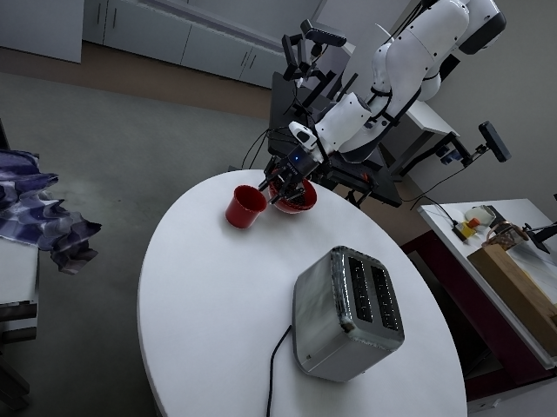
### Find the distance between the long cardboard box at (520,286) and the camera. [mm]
1225 millimetres

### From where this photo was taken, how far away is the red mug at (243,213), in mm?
764 millimetres

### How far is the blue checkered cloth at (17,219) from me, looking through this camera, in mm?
714 millimetres

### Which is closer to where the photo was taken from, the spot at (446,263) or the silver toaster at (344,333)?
the silver toaster at (344,333)

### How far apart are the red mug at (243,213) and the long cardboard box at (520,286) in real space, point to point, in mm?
1190 millimetres

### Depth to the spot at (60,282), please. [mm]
1202 millimetres

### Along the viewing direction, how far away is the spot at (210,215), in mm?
788 millimetres

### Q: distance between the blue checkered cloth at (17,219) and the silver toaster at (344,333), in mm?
771 millimetres

